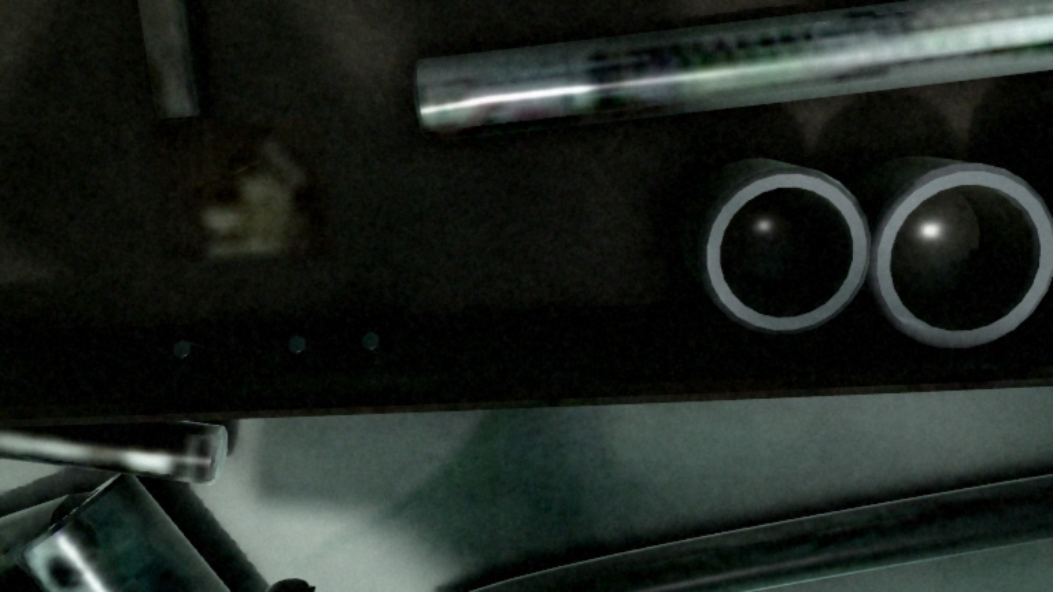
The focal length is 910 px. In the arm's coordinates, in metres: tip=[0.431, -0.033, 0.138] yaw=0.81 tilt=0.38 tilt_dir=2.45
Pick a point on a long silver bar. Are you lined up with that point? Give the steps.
Long silver bar: at (446, 102)
Going straight down, the gripper lands at: (522, 402)
Gap right in the image ≈ -0.014 m
Gap up in the image ≈ 0.056 m
Image right, in the arm's axes = (cos(yaw), sin(yaw)) = (cos(0.81), sin(0.81)) = (0.689, 0.724)
Image up, in the arm's axes = (-sin(yaw), cos(yaw)) = (-0.724, 0.689)
Move = gap right × image right + gap up × image up = -0.014 × (0.689, 0.724) + 0.056 × (-0.724, 0.689) = (-0.050, 0.028) m
Target = tip + move = (0.431, -0.033) + (-0.050, 0.028) = (0.381, -0.005) m
Distance to move = √((-0.050)² + 0.028²) = 0.057 m
Lined up (within 0.02 m)? 0.057 ≥ 0.02, so no
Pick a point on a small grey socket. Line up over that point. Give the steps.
Small grey socket: at (731, 230)
Going straight down, the gripper lands at: (522, 402)
Gap right in the image ≈ 0.033 m
Gap up in the image ≈ 0.037 m
Image right, in the arm's axes = (cos(yaw), sin(yaw)) = (cos(0.81), sin(0.81)) = (0.689, 0.724)
Image up, in the arm's axes = (-sin(yaw), cos(yaw)) = (-0.724, 0.689)
Move = gap right × image right + gap up × image up = 0.033 × (0.689, 0.724) + 0.037 × (-0.724, 0.689) = (-0.004, 0.049) m
Target = tip + move = (0.431, -0.033) + (-0.004, 0.049) = (0.427, 0.016) m
Distance to move = √((-0.004)² + 0.049²) = 0.049 m
Lined up to begin with (within 0.02 m)? 0.049 ≥ 0.02, so no
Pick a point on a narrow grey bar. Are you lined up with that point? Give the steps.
Narrow grey bar: at (162, 51)
Going straight down, the gripper lands at: (522, 402)
Gap right in the image ≈ -0.064 m
Gap up in the image ≈ 0.061 m
Image right, in the arm's axes = (cos(yaw), sin(yaw)) = (cos(0.81), sin(0.81)) = (0.689, 0.724)
Image up, in the arm's axes = (-sin(yaw), cos(yaw)) = (-0.724, 0.689)
Move = gap right × image right + gap up × image up = -0.064 × (0.689, 0.724) + 0.061 × (-0.724, 0.689) = (-0.088, -0.004) m
Target = tip + move = (0.431, -0.033) + (-0.088, -0.004) = (0.343, -0.037) m
Distance to move = √((-0.088)² + (-0.004)²) = 0.088 m
Lined up (within 0.02 m)? 0.088 ≥ 0.02, so no
